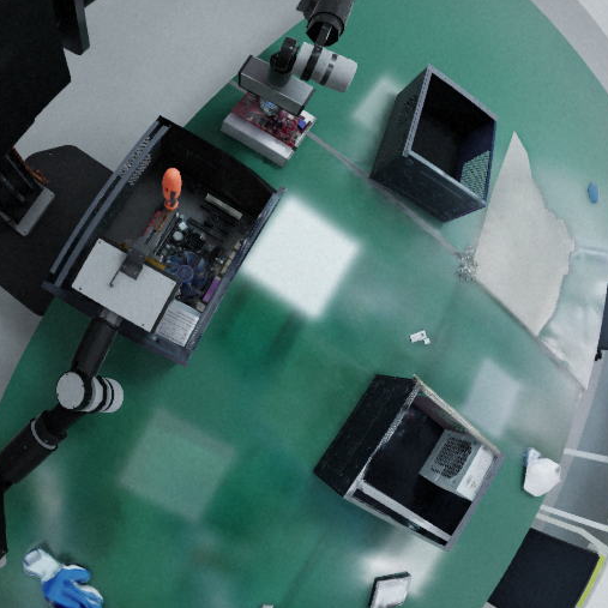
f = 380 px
| depth reading for point (405,486) | 860 millimeters |
| the black open computer case at (462,130) vs point (511,102) closest | the black open computer case at (462,130) |
| sensor-to-point (158,307) distance | 489 millimeters |
| the orange screwdriver at (167,184) depth (from camera) | 417 millimeters |
| more distant: point (335,106) or point (173,408) | point (335,106) |
